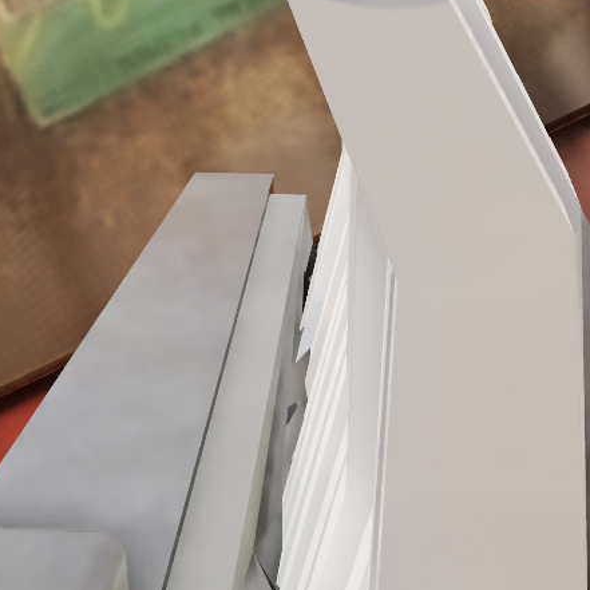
quick q: the spot at (44,230) under 50 cm from the cam?
=> Yes
How much farther than the spot at (323,84) is the spot at (34,501) from the camera in cm? Number only.
=> 2.2
Checking: how far is the spot at (20,331) from my camera right now in cm? Number only.
=> 24.6
